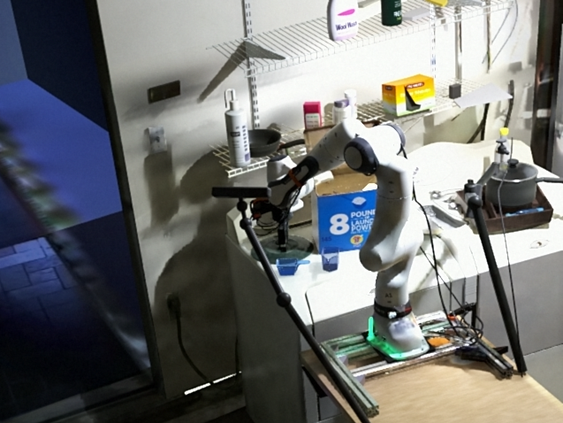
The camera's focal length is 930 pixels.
Input: Judging by the image, how wide do you think the yellow box at (410,89) is?
Output: 0.15m.
Input: What is the distance between the camera and the black frying pan at (264,146)?
Output: 3.60m.
Input: How long is the yellow box at (410,89) physically?
Output: 0.21m.
Input: Can you tell how far the white pump bottle at (236,127) is from the camera?
Output: 3.49m.
